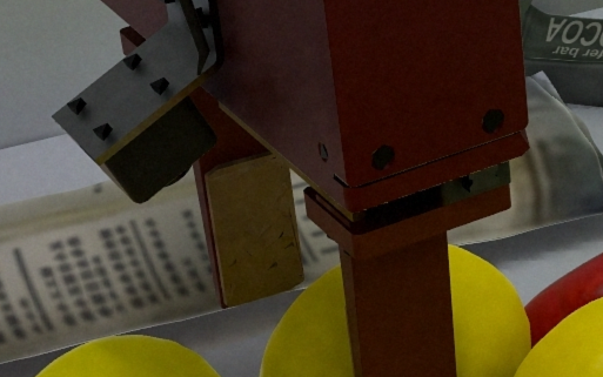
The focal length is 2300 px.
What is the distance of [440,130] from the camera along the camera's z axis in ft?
1.526

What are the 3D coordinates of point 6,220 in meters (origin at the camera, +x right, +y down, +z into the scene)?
(-0.083, 0.009, 0.652)

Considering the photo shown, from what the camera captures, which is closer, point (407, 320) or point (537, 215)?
point (407, 320)

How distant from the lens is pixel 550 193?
668 millimetres

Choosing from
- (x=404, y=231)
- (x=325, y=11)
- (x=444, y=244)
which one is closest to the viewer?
(x=325, y=11)

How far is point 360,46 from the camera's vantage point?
44.9 cm

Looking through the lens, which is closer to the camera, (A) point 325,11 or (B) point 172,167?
(A) point 325,11

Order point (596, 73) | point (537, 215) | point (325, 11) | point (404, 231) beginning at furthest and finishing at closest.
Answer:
point (596, 73), point (537, 215), point (404, 231), point (325, 11)

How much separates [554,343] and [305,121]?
0.102m

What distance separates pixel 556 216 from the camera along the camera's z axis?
26.26 inches

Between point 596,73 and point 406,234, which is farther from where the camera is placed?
point 596,73

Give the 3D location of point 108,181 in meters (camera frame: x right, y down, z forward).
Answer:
(-0.056, -0.002, 0.675)

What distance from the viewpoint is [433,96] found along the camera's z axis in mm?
461

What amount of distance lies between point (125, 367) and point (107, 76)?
66mm

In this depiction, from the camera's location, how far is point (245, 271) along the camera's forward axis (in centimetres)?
59.1

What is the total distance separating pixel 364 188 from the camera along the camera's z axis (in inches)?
18.19

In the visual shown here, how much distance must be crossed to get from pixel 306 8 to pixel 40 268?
0.203 metres

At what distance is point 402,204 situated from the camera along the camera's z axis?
482 millimetres

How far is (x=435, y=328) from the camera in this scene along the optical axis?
517 mm

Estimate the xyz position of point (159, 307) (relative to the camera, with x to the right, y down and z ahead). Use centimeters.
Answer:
(-3.9, 3.3, 63.2)

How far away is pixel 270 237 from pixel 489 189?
0.118 metres

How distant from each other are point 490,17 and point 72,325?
8.11 inches

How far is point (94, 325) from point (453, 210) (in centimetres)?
17.5
